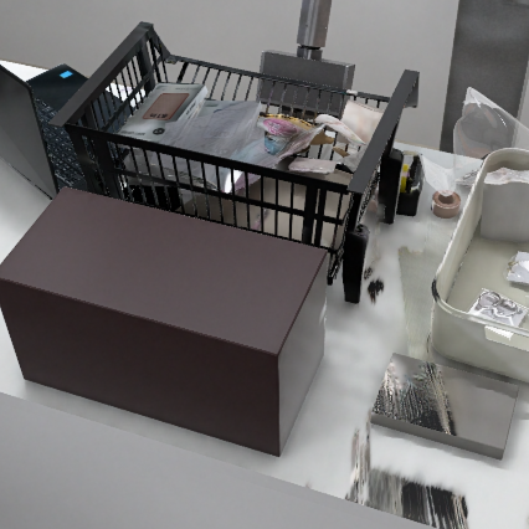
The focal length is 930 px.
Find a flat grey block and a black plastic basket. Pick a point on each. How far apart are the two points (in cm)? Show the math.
Flat grey block: at (477, 401), depth ≈ 120.9 cm
Black plastic basket: at (90, 92), depth ≈ 131.3 cm
Offset in the image plane ≈ 67.2 cm
Depth offset = 131.3 − 120.9 = 10.4 cm
Straight-line distance = √(offset in the image plane² + depth offset²) = √(67.2² + 10.4²) = 68.0 cm
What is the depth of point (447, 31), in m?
3.124
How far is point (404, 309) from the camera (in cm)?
135.8
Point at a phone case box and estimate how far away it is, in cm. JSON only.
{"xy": [170, 99], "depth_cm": 144.9}
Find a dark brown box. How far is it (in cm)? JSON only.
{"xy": [235, 358], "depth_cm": 106.8}
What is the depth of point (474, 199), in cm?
140.5
